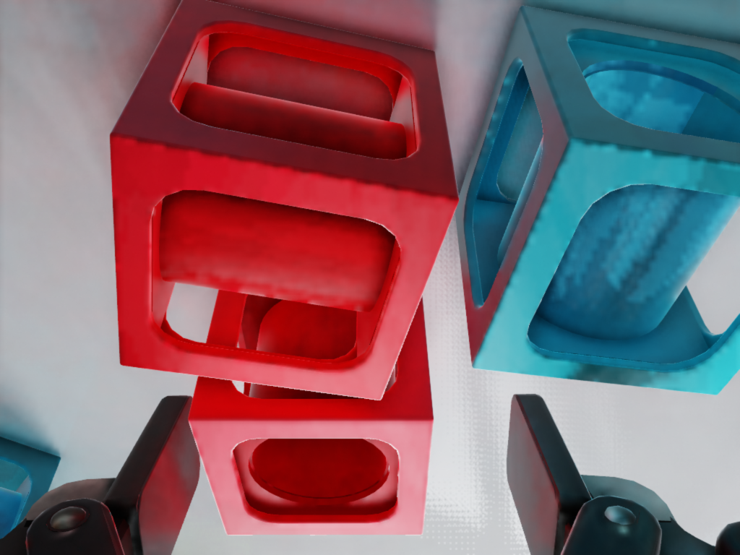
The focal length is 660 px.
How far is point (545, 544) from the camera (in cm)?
11.3
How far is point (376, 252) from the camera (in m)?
0.101
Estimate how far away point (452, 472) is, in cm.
21.6
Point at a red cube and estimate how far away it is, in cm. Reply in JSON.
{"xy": [318, 196], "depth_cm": 8.6}
